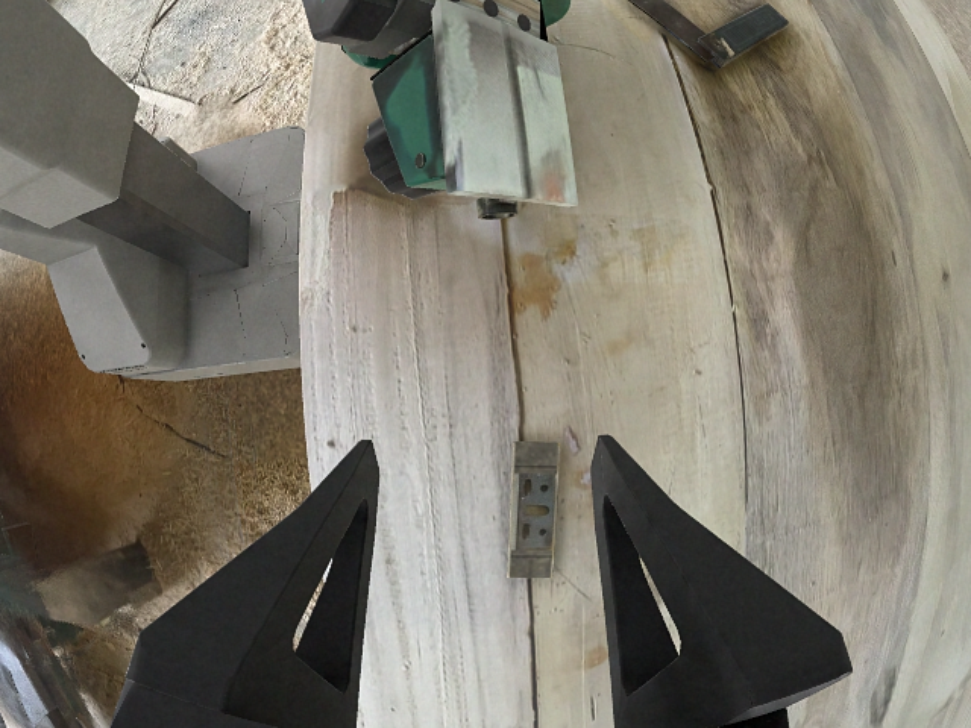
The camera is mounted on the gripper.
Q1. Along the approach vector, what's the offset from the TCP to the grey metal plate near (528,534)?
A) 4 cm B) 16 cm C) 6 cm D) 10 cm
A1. C) 6 cm

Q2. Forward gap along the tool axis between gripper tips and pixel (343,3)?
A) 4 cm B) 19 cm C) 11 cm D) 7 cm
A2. C) 11 cm

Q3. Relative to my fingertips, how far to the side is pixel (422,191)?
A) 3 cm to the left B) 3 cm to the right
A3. A) 3 cm to the left

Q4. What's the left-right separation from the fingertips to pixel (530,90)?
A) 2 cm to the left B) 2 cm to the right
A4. B) 2 cm to the right

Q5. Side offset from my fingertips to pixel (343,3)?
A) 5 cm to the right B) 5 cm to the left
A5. B) 5 cm to the left

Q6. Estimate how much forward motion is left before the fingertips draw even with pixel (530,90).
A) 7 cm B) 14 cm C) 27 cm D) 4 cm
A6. B) 14 cm

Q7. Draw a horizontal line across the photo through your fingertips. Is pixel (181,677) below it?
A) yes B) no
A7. A) yes

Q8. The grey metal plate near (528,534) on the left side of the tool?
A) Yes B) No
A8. B) No

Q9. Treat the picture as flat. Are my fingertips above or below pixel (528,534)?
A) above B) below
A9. A) above

